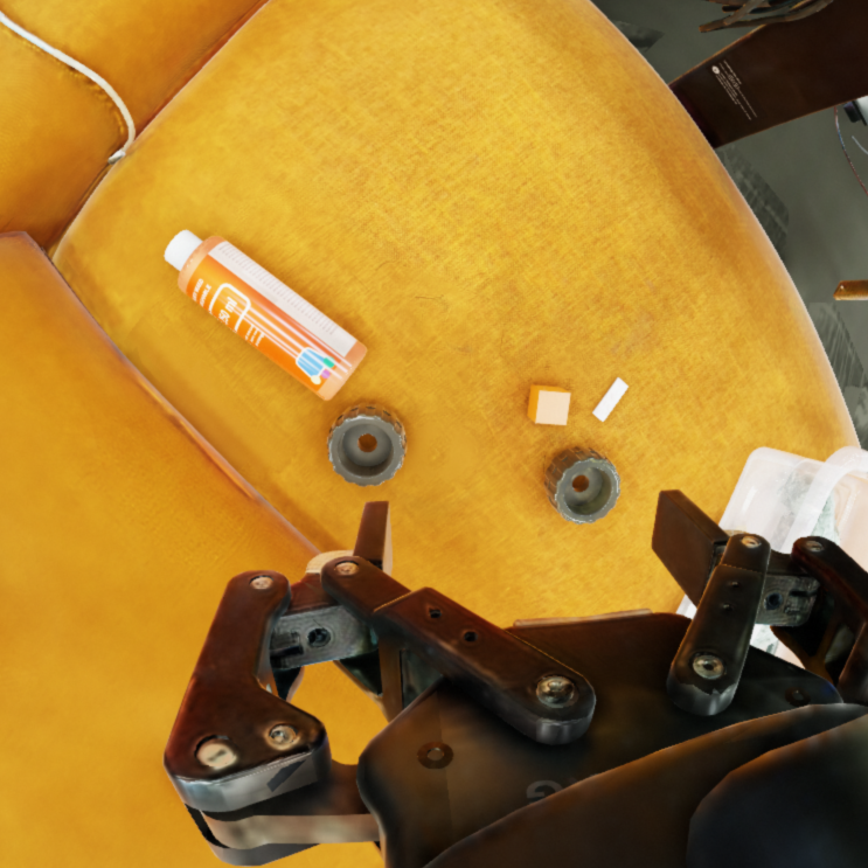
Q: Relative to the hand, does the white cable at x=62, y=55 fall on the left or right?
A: left
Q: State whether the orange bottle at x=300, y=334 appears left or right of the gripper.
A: left
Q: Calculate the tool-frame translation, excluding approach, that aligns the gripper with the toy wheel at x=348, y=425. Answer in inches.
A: left by 3.4 inches, down by 1.2 inches
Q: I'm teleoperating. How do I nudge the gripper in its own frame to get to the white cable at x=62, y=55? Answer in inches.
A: left by 10.7 inches, up by 9.8 inches, forward by 5.1 inches
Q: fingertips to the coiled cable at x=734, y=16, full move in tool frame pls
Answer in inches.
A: right by 6.8 inches, up by 10.7 inches, forward by 5.1 inches
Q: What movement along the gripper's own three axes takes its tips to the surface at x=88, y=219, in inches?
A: left by 12.4 inches, up by 5.7 inches, forward by 9.3 inches
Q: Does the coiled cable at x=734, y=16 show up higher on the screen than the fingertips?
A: yes
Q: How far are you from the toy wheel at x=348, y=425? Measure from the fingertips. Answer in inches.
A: 8.9 inches
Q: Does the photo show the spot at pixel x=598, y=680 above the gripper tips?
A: no
